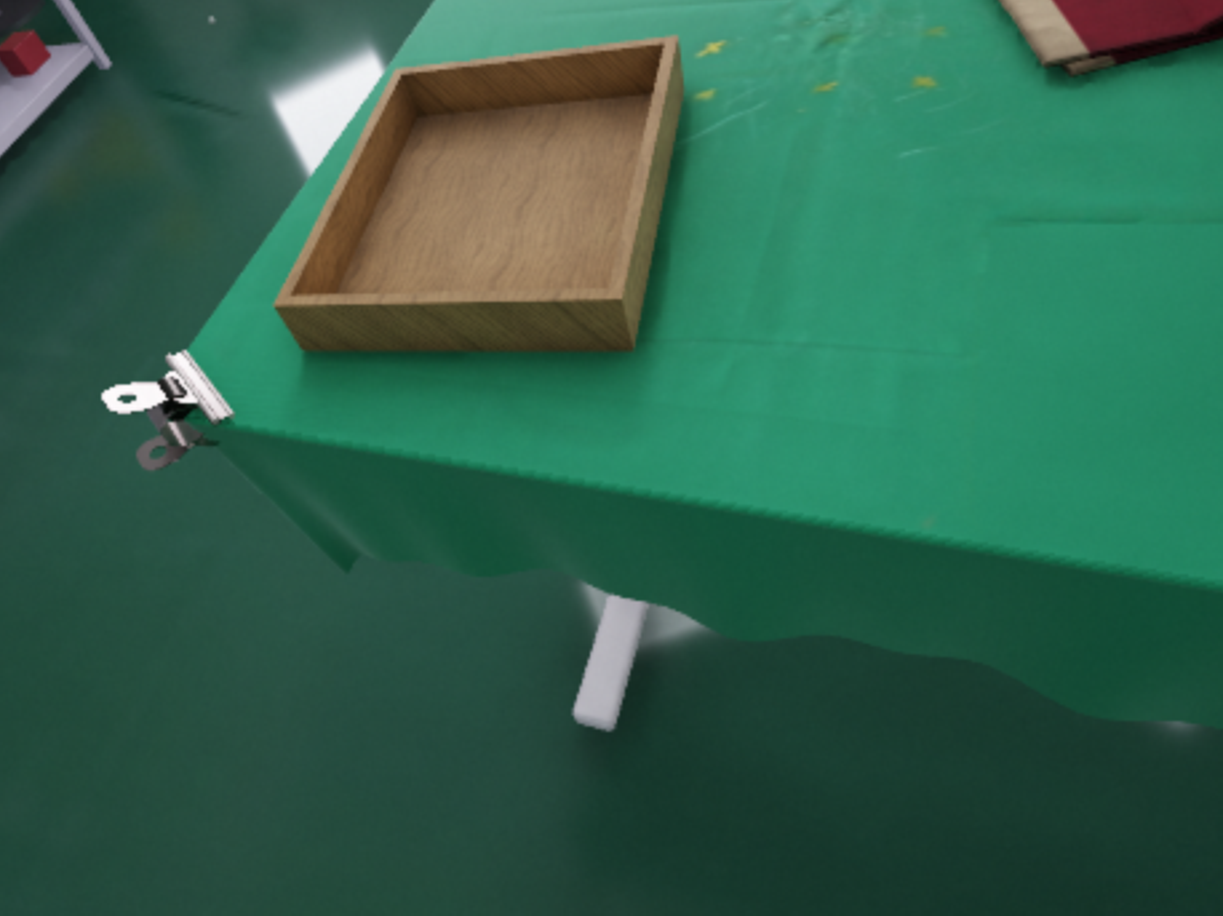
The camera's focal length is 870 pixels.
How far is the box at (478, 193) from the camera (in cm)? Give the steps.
True size ~ 20.7 cm
Edges: (331, 193), (664, 193)
Size in the image = 664 - 331 = 333 px
Distance = focal length * true size / size in the image = 870 * 20.7 / 333 = 54.1 cm
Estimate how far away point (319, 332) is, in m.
0.51
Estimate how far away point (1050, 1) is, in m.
0.53
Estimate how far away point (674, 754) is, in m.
1.01
